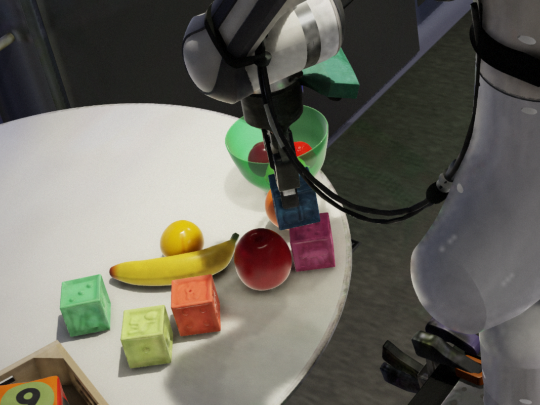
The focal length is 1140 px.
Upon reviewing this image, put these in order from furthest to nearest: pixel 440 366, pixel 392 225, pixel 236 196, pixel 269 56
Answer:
pixel 392 225 > pixel 236 196 > pixel 440 366 > pixel 269 56

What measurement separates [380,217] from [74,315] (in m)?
1.905

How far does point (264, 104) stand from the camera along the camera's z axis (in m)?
1.158

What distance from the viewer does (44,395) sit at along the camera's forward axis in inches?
51.49

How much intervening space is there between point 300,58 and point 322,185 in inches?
6.49

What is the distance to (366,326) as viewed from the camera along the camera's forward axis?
9.692 ft

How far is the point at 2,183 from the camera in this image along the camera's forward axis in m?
1.822

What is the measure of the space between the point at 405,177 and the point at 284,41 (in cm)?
226.0

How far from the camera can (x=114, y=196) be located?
1.743 metres

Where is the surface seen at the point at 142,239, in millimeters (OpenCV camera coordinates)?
(-184, 54, 1645)

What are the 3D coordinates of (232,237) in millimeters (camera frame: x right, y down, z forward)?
(-52, 49, 1576)

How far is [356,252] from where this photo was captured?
3194mm

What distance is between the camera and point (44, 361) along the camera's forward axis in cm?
140.7

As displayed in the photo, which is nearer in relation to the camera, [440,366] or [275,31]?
[275,31]

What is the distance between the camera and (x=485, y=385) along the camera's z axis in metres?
1.163

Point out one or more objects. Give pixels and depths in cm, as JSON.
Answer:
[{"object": "yellow banana", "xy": [136, 273], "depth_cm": 154.3}, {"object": "toy apple", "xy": [253, 261], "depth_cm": 147.5}, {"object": "yellow green cube", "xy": [153, 348], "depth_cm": 141.9}, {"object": "orange cube", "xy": [200, 306], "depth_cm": 144.0}]

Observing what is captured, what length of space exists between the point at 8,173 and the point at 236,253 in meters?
0.527

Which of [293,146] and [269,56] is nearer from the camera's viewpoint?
[269,56]
